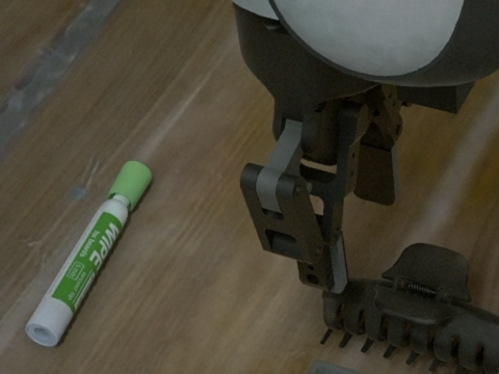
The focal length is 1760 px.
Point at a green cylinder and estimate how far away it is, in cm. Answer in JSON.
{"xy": [130, 188], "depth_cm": 94.8}
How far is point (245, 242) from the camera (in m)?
0.934
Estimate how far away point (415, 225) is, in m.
0.931
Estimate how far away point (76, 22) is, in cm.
107.6
